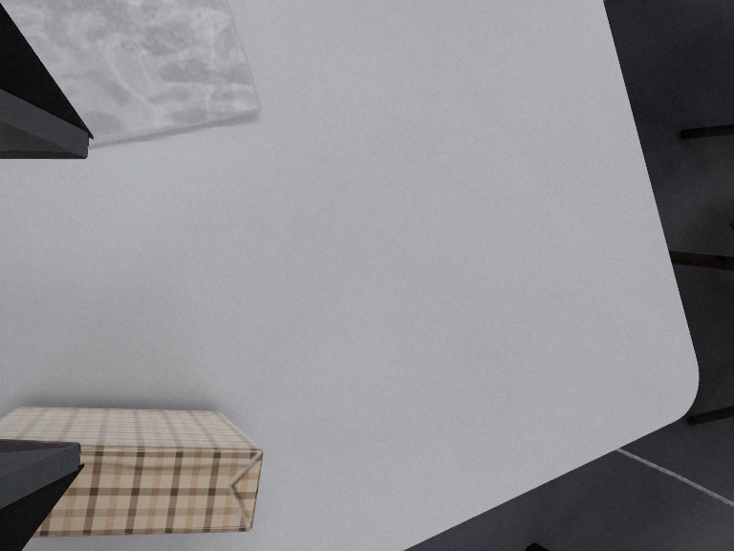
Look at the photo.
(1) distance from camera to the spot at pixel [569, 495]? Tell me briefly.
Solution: The spot at pixel [569, 495] sits 134.1 cm from the camera.
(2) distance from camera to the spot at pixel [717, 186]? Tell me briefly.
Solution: The spot at pixel [717, 186] sits 155.3 cm from the camera.
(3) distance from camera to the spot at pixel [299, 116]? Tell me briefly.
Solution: The spot at pixel [299, 116] sits 36.8 cm from the camera.
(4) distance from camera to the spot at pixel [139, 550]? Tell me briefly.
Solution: The spot at pixel [139, 550] sits 32.0 cm from the camera.
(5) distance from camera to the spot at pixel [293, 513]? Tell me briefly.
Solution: The spot at pixel [293, 513] sits 35.0 cm from the camera.
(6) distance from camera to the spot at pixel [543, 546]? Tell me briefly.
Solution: The spot at pixel [543, 546] sits 131.0 cm from the camera.
